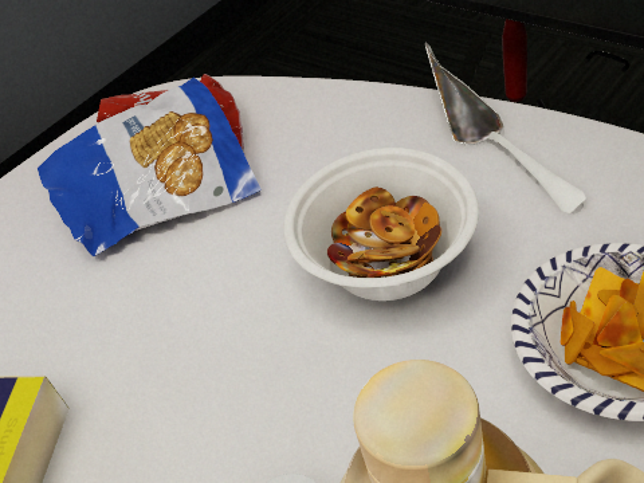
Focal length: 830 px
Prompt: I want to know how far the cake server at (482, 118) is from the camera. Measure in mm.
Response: 761 mm

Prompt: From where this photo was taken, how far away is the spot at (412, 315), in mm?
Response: 627 mm

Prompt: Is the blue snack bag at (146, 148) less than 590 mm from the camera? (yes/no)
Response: no

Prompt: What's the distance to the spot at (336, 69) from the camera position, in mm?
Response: 2242 mm

